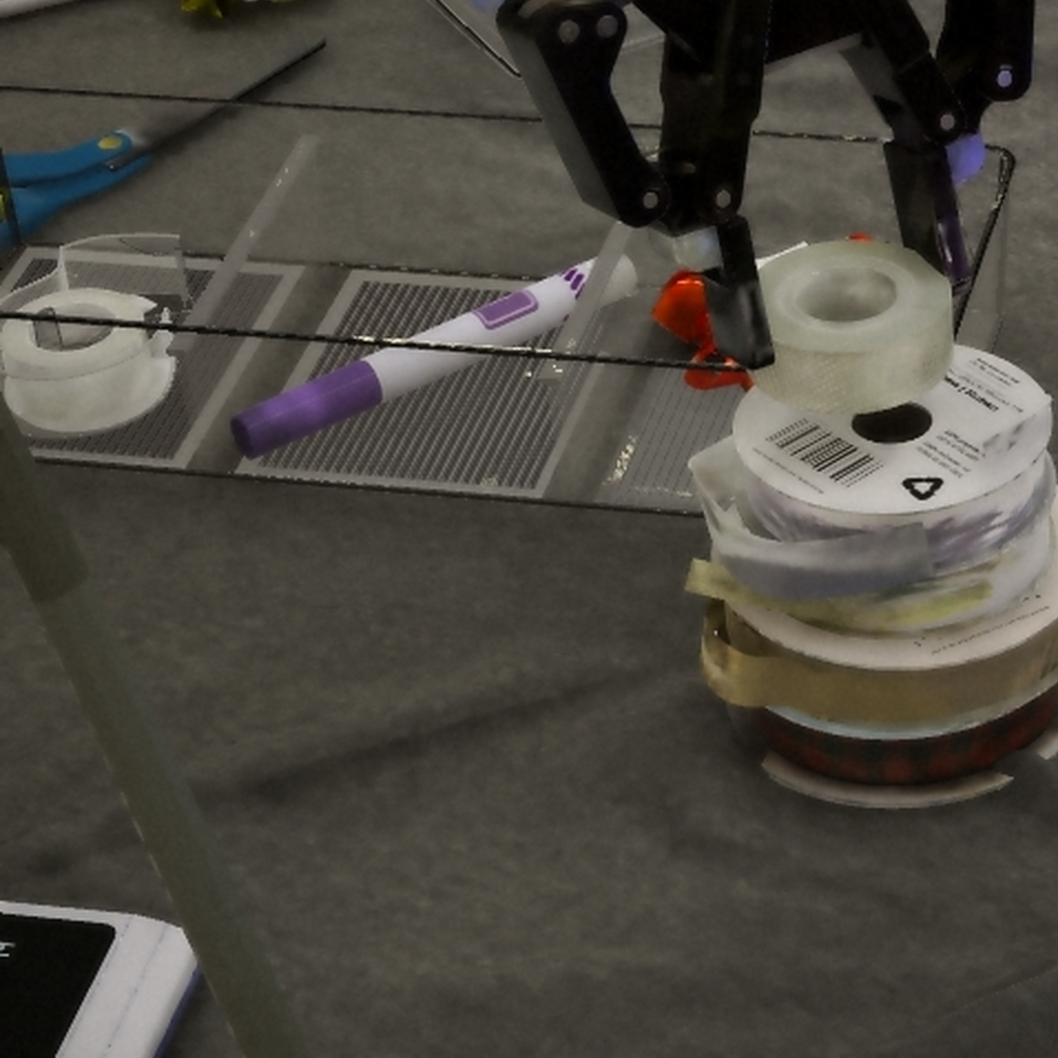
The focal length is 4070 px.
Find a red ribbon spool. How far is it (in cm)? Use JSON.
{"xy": [800, 753], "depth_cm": 104.9}
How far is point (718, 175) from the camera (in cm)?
98.8
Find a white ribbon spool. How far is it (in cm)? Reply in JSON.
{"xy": [853, 490], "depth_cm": 101.5}
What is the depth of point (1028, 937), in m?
1.00
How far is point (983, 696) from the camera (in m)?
1.03
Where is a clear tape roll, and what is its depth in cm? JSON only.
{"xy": [868, 333], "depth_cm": 100.6}
